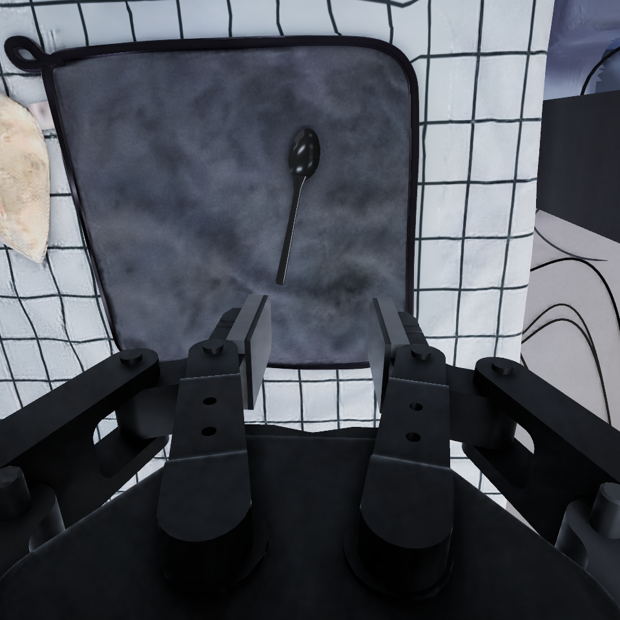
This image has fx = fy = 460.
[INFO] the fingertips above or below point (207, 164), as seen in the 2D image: Below.
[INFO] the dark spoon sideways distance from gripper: Left: 1.7cm.
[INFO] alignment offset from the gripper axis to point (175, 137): Left: 12.3cm and up: 4.8cm.
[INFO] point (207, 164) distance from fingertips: 27.9cm.
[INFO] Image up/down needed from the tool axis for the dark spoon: Up.
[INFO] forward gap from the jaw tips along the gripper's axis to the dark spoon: 25.7cm.
